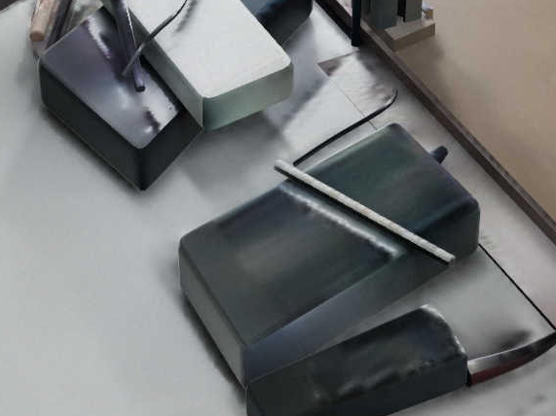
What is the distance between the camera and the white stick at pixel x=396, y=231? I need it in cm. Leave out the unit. 146
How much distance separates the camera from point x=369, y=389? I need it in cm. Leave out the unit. 138
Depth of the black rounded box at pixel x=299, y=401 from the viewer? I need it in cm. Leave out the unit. 137
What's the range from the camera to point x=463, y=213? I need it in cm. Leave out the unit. 149
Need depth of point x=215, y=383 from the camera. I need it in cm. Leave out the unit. 143
